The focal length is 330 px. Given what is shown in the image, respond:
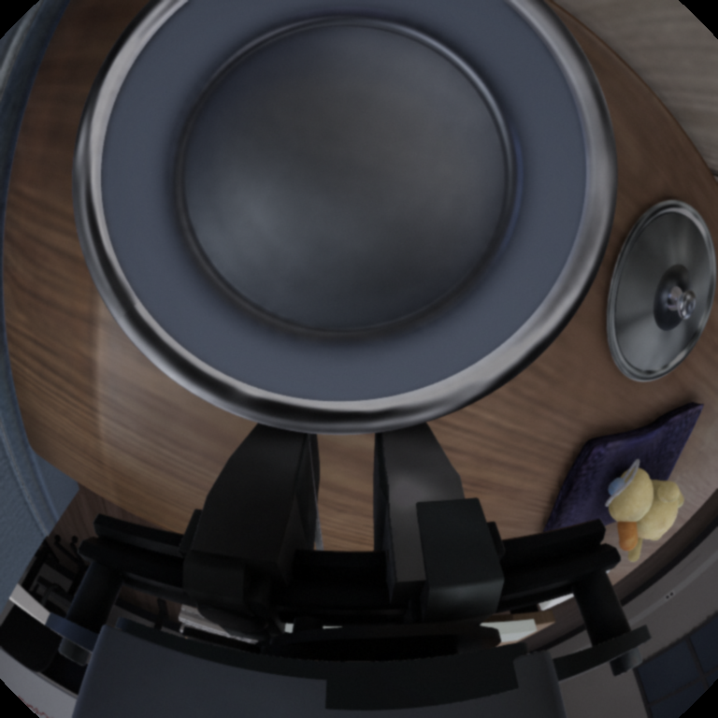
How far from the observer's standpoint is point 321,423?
0.200ft

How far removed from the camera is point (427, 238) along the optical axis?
0.075 m

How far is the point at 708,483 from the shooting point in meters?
0.188

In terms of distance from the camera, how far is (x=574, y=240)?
49mm

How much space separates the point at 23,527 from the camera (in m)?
0.150

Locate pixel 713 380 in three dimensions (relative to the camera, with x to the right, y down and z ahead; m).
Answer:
(0.237, 0.015, 0.129)

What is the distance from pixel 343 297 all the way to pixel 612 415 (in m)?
0.155

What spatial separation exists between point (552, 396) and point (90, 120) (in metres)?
0.176

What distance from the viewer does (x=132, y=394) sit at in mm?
129

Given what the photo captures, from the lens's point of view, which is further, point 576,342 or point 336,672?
point 576,342

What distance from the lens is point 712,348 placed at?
0.389 ft

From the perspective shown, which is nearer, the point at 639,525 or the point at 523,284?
the point at 523,284

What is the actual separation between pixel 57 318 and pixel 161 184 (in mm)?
111

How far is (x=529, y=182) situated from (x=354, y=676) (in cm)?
8.7

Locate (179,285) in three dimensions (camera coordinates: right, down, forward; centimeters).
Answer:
(-4.1, -1.7, 6.6)

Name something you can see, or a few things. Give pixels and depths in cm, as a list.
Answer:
- silver pot lid [656, 316]: 10.7 cm

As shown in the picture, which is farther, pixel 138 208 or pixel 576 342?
pixel 576 342

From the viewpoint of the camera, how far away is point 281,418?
61 millimetres
